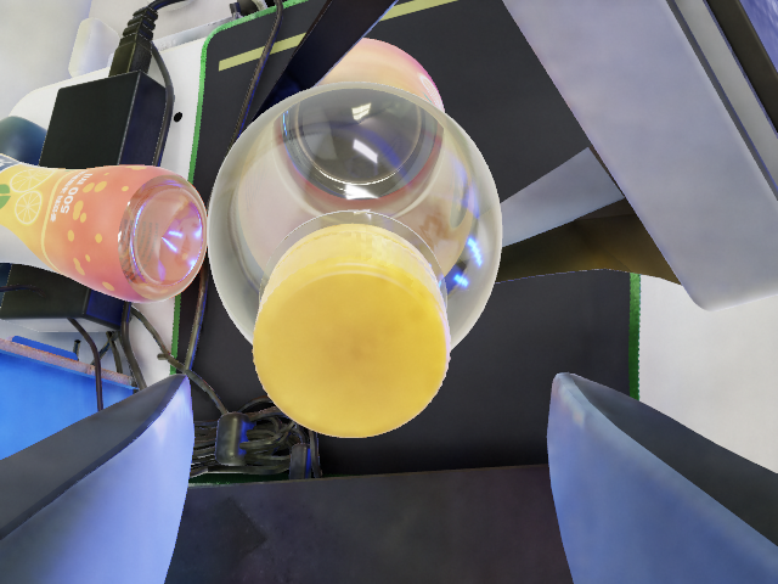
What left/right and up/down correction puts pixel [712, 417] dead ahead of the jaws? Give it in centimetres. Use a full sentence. Aiming the tool tip at pixel [712, 417] without moving forward requires 14.9 centimetres right and 13.5 centimetres down.
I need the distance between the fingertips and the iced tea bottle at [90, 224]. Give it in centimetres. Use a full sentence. Measured at the fingertips, my distance to the iced tea bottle at [90, 224] is 32.2 centimetres.
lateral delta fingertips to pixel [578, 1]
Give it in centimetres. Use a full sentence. The off-center distance of pixel [578, 1] from the gripper centerline is 2.7 centimetres right.
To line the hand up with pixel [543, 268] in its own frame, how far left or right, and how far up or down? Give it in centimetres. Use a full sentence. It's 4.1 centimetres right and 1.7 centimetres down in the gripper's frame.
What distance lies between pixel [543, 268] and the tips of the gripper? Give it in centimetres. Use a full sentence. From the end effector fingertips to pixel [543, 268] it is 11.4 centimetres.
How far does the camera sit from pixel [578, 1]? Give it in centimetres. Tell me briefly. From the lens, pixel [578, 1] is about 11.6 centimetres away.
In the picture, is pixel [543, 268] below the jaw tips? No.
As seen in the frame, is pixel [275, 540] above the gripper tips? No.
